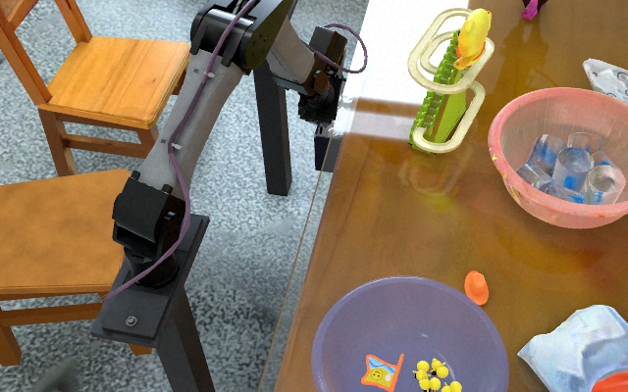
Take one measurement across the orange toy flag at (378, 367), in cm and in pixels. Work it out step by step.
True size ≈ 4.1 cm
Endpoints: (367, 364), (398, 373)
Size in the image = sqrt((398 - 367)^2 + (373 - 364)^2) = 32 px
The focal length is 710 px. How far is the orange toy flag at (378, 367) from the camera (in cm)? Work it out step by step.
Distance = focal length * true size / size in the image = 710 * 4.1 / 32 = 91.0 cm
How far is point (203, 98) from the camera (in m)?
0.935
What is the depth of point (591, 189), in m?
1.024
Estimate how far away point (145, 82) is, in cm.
164.8
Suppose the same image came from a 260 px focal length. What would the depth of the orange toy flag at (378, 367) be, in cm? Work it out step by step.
Distance = focal length * true size / size in the image = 260 * 4.1 / 32 = 33.3 cm
